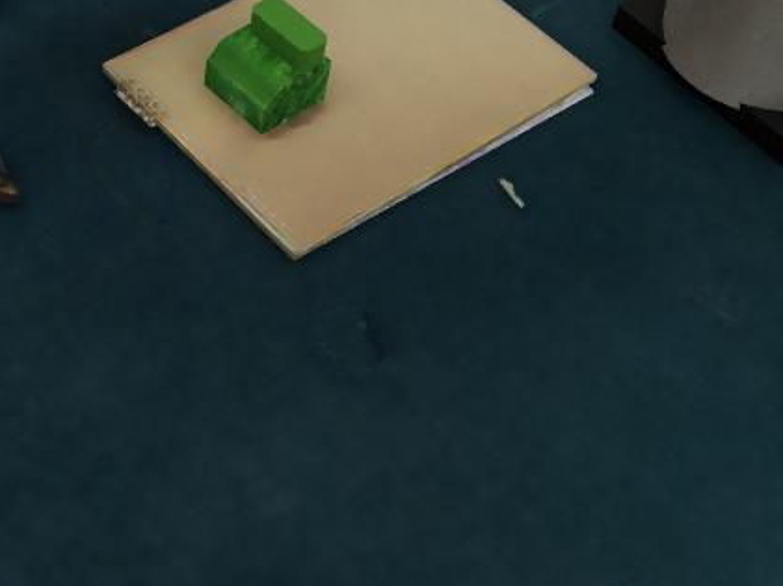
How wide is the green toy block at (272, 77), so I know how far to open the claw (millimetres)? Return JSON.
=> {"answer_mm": 79}
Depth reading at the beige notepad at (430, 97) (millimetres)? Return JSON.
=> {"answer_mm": 1176}
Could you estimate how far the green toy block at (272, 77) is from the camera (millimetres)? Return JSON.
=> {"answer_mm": 1123}
